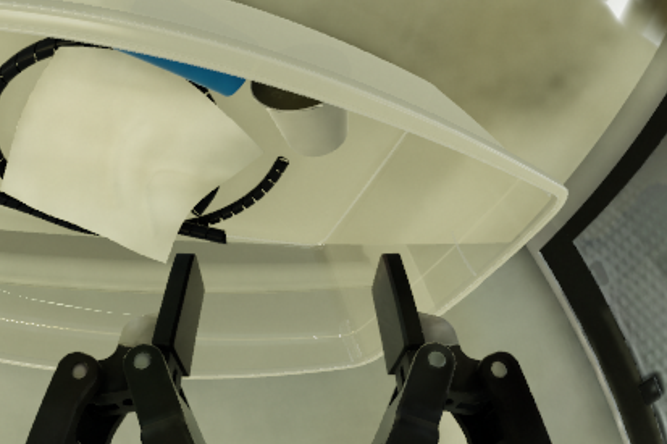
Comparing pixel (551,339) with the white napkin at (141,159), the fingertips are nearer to the white napkin.
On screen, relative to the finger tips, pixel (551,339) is lower.
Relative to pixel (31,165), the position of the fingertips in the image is lower.
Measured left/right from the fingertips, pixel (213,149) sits 42 millimeters to the left.
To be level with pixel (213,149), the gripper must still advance 86 millimeters.
